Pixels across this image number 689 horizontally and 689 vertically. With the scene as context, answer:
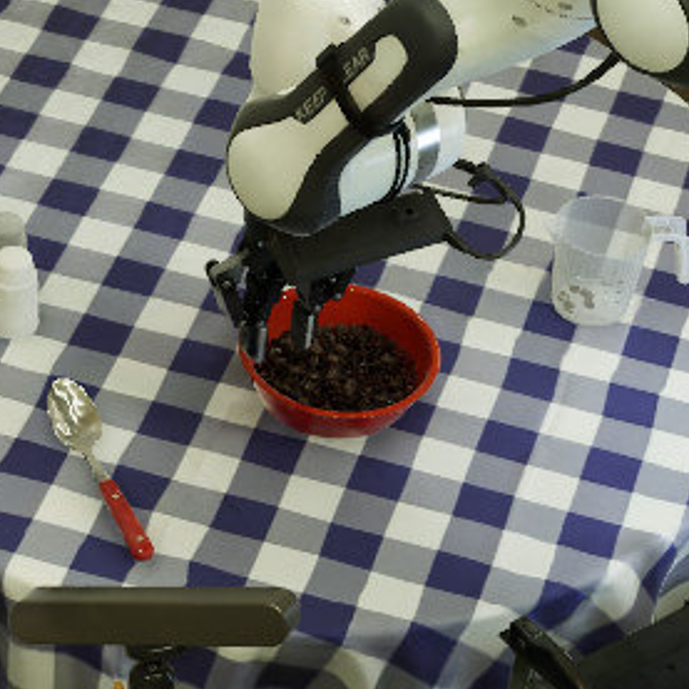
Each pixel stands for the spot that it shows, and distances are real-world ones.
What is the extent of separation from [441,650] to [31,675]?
0.32 m

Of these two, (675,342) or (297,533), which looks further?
(675,342)

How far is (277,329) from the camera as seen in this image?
2568 mm

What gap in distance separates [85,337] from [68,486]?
17.8cm

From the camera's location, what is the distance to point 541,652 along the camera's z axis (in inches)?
90.38

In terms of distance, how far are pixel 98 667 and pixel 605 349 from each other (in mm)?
538

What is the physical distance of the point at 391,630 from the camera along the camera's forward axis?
7.768 feet

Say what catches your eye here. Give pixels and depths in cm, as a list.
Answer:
- spoon (83, 434): 249.4 cm
- white shaker (18, 272): 253.7 cm
- red bowl (376, 314): 257.8 cm
- clear jug (615, 249): 267.6 cm

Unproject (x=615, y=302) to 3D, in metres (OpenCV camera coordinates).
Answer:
(0.228, -0.036, 2.633)

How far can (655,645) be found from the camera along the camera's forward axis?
2.37 metres

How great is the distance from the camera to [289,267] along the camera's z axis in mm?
2260

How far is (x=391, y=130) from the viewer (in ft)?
6.83

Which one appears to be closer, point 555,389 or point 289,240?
point 289,240

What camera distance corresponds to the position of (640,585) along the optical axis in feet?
8.09

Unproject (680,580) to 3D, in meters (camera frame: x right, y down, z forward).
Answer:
(0.278, 0.196, 2.591)

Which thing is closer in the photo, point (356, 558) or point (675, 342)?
point (356, 558)

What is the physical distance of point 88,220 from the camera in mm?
2701

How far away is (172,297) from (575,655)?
0.46 m
